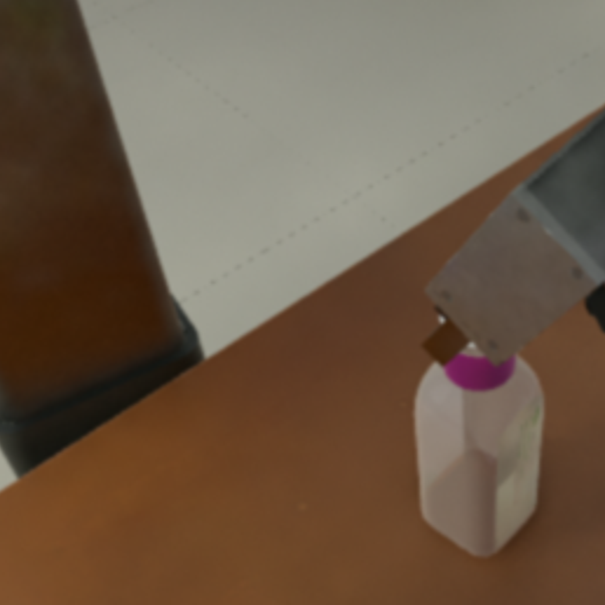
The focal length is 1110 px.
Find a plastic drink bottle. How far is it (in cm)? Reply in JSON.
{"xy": [479, 472], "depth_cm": 62.2}
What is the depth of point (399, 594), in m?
0.687
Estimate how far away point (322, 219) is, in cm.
198.3
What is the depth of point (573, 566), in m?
0.696
